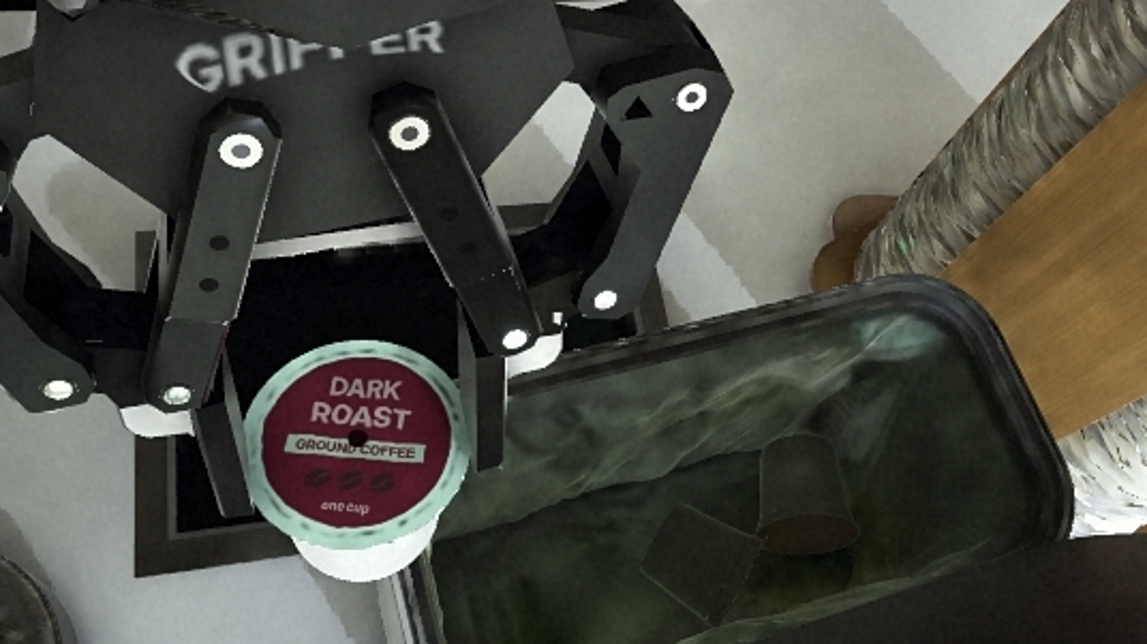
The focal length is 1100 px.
Q1. Estimate the distance from the camera to the coffee pod located at <384, 409>. Reply in plain English.
A1. From the viewpoint of this photo, the coffee pod located at <384, 409> is 9.9 in away.

Q2. I'm wondering whether the coffee pod located at <384, 409> is less wide than 4 in. Yes or no?
A2. yes

